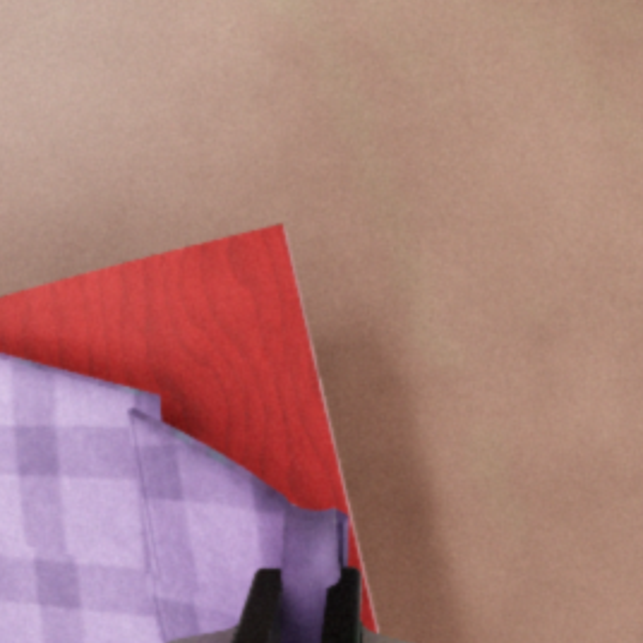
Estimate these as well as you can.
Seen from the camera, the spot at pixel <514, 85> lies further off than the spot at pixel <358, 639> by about sixteen centimetres.
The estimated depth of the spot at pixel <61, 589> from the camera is twenty centimetres.
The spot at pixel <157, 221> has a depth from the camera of twenty-nine centimetres.
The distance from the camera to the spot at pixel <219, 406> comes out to twenty-one centimetres.
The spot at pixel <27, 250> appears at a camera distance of twenty-nine centimetres.
